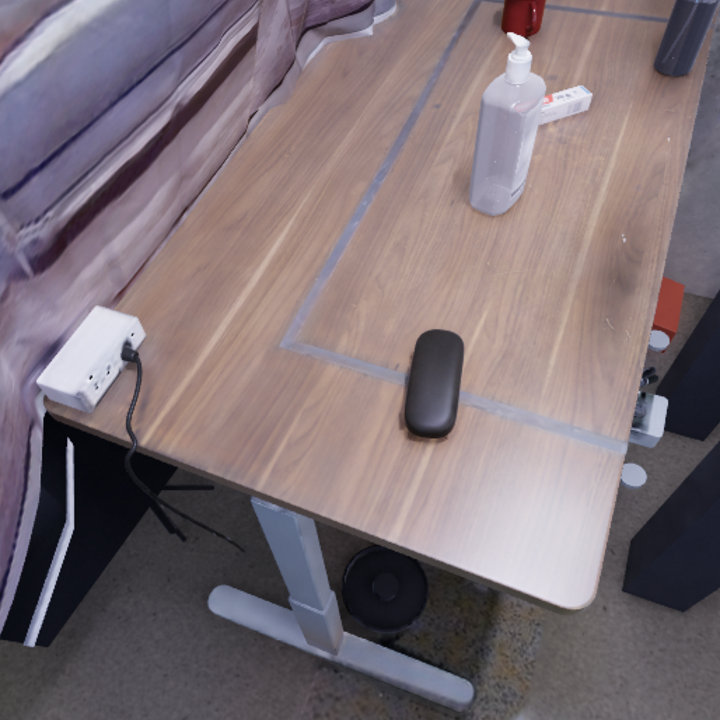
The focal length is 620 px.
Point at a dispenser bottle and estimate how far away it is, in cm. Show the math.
Pixel: (510, 122)
Opposite edges: (488, 214), (515, 84)
Span in pixels = √((515 - 488)² + (214 - 84)²) = 133 px
Physical span ≈ 18.9 cm
Depth = focal length · physical span / span in pixels = 620 · 18.9 / 133 = 88.1 cm
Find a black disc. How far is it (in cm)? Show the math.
Pixel: (392, 607)
Opposite edges: (343, 575), (425, 607)
Span in pixels = √((425 - 343)² + (607 - 575)²) = 88 px
Physical span ≈ 20.6 cm
Depth = focal length · physical span / span in pixels = 620 · 20.6 / 88 = 145.1 cm
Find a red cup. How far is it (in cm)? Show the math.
Pixel: (524, 3)
Opposite edges: (504, 0), (544, 9)
Span in pixels = √((544 - 504)² + (9 - 0)²) = 41 px
Physical span ≈ 8.2 cm
Depth = focal length · physical span / span in pixels = 620 · 8.2 / 41 = 124.0 cm
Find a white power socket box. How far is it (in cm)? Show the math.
Pixel: (74, 388)
Opposite edges: (59, 403), (130, 315)
Span in pixels = √((130 - 59)² + (403 - 315)²) = 113 px
Physical span ≈ 15.2 cm
Depth = focal length · physical span / span in pixels = 620 · 15.2 / 113 = 83.4 cm
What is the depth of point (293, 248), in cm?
98.1
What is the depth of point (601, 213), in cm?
97.8
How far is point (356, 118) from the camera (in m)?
1.161
